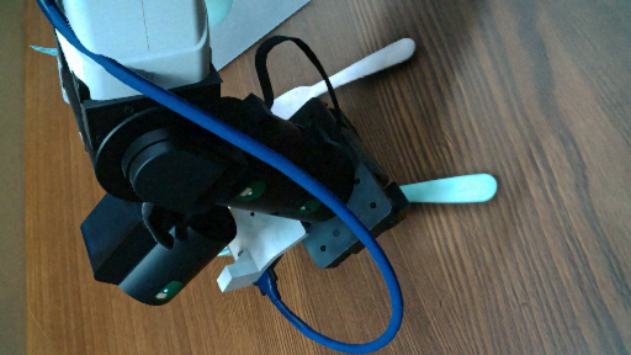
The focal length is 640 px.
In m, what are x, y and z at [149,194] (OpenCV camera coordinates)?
(-0.071, 0.007, 0.277)

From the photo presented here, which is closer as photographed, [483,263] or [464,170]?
[483,263]

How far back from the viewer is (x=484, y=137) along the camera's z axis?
495 millimetres

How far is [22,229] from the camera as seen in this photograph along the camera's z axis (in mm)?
818

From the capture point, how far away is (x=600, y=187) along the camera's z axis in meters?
0.434

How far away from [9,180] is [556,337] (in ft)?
2.309

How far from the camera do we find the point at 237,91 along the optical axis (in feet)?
2.212

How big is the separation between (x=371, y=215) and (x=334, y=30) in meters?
0.275

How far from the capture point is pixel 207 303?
1.977 ft

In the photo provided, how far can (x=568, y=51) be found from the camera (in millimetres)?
478

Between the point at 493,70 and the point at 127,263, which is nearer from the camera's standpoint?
the point at 127,263

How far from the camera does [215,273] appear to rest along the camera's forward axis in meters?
0.610

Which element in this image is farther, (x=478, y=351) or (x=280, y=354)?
(x=280, y=354)

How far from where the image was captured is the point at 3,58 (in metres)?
0.938

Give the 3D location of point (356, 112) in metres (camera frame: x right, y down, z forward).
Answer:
(0.037, -0.058, 0.574)

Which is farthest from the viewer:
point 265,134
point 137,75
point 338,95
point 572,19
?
point 338,95

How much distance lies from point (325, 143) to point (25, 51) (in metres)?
0.769

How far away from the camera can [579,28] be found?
479mm

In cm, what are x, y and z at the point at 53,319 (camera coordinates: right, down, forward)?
(-29.6, 16.1, 72.8)

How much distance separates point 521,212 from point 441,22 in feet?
0.615

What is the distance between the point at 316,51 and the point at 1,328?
472 millimetres

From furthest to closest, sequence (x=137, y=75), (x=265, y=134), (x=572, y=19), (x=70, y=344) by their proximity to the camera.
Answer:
1. (x=70, y=344)
2. (x=572, y=19)
3. (x=265, y=134)
4. (x=137, y=75)

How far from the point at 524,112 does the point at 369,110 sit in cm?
13.9
